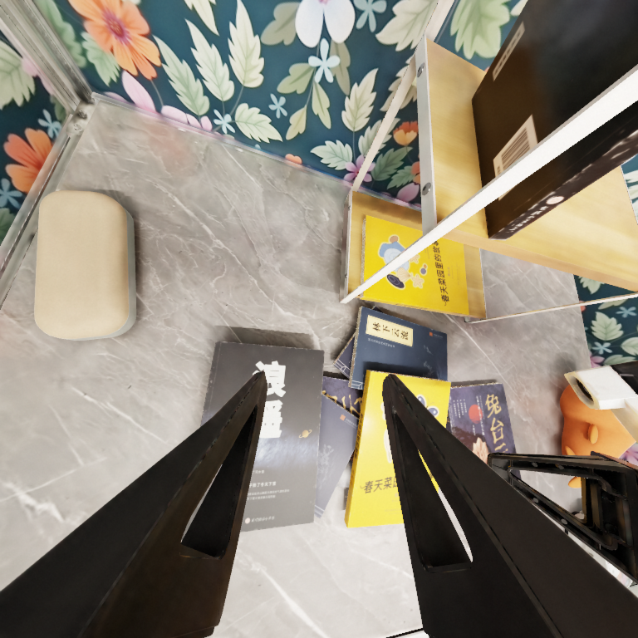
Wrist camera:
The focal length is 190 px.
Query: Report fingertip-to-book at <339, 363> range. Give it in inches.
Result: 7.7
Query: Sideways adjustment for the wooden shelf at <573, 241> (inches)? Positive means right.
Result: +9.1
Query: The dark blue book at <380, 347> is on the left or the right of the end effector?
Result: right
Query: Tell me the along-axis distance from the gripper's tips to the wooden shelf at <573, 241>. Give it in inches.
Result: 5.2
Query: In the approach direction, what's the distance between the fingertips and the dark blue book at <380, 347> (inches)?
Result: 6.5
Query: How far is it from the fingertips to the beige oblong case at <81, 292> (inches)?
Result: 11.3
